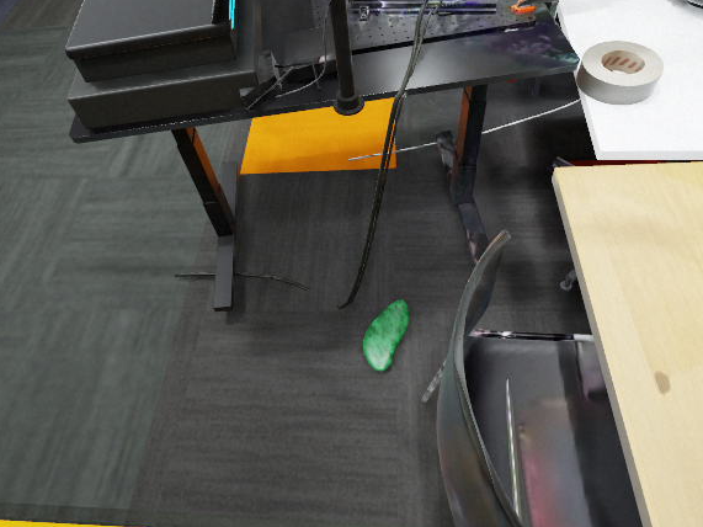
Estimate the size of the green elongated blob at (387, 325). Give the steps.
Physical span ≈ 22.3 cm
Edges: (370, 365), (399, 300)
Span in the image = √((399 − 370)² + (365 − 300)²) = 71 px
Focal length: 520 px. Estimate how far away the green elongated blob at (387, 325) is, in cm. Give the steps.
Depth = focal length × physical span / span in the image = 520 × 22.3 / 71 = 163.3 cm
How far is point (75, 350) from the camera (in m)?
1.66
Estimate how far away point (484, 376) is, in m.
1.00
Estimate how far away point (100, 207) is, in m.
2.04
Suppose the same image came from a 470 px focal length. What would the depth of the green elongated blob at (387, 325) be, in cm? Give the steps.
Depth = focal length × physical span / span in the image = 470 × 22.3 / 71 = 147.6 cm
